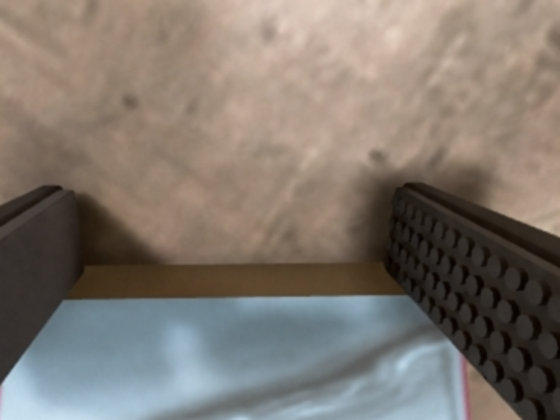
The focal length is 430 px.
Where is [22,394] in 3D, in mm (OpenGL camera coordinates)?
(-62, -45, -92)

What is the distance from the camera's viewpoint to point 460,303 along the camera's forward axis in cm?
7.3

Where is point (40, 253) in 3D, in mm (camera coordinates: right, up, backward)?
(-43, -8, -72)

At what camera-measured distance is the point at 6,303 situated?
59 millimetres

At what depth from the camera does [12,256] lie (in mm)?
62

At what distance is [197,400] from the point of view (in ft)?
0.33

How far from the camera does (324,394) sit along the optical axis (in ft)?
0.34

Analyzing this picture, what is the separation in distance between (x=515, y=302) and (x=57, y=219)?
0.08m

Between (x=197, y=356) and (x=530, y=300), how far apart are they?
0.219 feet

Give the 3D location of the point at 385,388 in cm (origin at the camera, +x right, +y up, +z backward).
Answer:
(2.5, -4.4, -10.5)

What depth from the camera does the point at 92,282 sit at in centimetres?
9.4

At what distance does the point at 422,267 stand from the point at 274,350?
0.122ft

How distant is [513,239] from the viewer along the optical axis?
6.6 cm

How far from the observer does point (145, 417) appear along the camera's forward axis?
0.325ft

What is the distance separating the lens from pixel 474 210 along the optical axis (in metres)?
0.08

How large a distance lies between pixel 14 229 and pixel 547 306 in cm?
7.5

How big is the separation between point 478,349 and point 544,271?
0.67 inches
